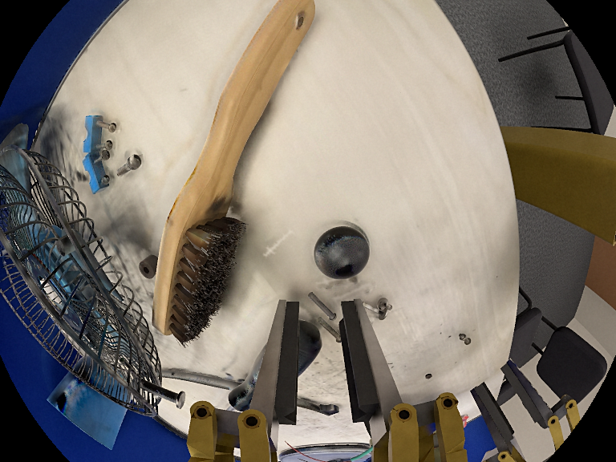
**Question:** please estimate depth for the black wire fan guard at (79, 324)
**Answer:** 4.9 in

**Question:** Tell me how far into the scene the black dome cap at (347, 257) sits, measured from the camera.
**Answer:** 4.8 in

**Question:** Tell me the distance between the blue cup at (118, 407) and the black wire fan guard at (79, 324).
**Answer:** 6.6 in

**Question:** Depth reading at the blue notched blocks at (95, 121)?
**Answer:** 3.7 in

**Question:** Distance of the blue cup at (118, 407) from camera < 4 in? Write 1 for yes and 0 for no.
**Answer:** 0

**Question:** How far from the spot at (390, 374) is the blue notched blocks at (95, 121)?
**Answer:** 8.7 in

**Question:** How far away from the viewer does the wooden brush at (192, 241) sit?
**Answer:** 3.5 in

